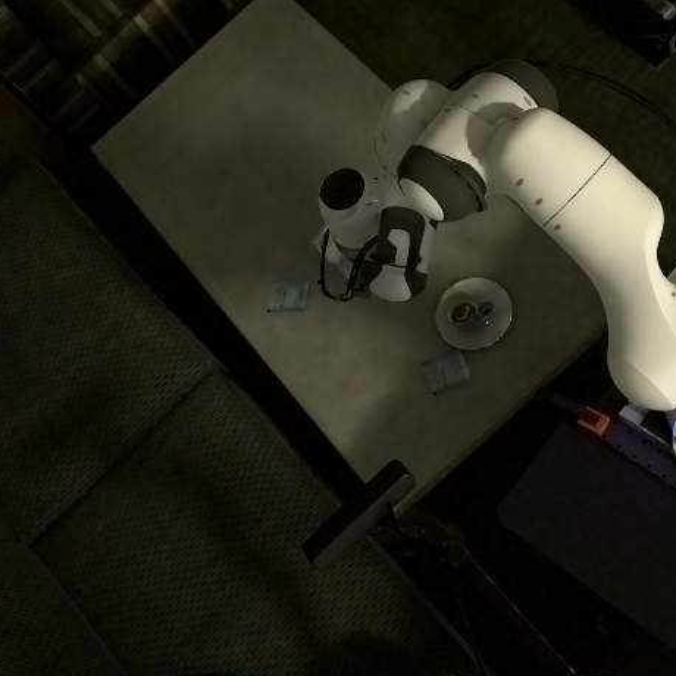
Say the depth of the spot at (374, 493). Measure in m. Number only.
1.50
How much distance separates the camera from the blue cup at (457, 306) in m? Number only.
2.11
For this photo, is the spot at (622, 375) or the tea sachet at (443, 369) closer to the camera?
spot at (622, 375)
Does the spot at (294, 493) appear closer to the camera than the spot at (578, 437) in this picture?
No
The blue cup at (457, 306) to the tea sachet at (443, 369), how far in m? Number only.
0.12
